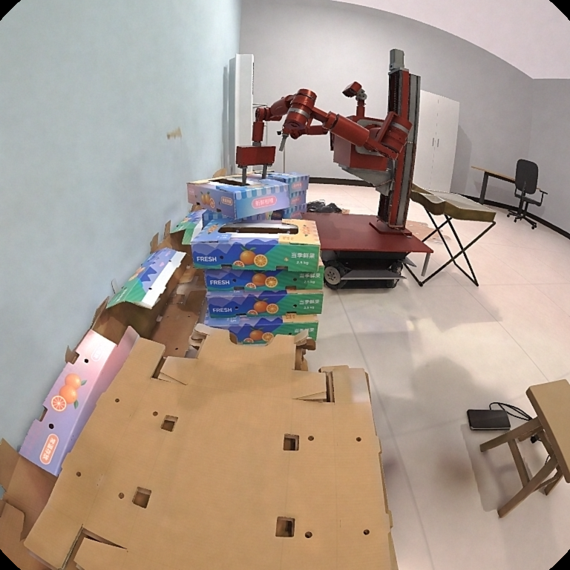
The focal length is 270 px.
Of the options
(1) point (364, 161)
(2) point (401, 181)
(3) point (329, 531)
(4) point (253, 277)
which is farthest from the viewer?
(2) point (401, 181)

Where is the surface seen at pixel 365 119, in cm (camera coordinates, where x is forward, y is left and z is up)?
(87.9, -31.5, 64.6)

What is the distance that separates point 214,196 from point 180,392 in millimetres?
678

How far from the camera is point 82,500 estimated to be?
268mm

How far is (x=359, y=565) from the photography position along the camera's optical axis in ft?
0.803

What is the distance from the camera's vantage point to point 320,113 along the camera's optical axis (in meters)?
0.681

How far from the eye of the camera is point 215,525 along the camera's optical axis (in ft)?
0.998

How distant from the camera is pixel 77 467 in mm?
316

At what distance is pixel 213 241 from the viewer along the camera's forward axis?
31.45 inches

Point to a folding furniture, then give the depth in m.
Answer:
[461,212], 1.064 m

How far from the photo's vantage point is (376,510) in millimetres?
333

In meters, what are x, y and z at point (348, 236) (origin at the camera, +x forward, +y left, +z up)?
(1.191, -0.291, 0.223)

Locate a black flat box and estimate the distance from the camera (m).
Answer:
[494, 418], 0.590 m

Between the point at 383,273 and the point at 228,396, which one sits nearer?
the point at 228,396

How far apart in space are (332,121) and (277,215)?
2.817 ft

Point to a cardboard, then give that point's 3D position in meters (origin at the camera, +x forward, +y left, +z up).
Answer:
(228,508), at (0.334, 0.096, -0.378)

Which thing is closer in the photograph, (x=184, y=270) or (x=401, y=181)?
(x=401, y=181)

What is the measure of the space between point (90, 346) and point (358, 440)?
681mm

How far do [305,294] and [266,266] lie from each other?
0.173 meters

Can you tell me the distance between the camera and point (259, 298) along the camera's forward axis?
89.3cm
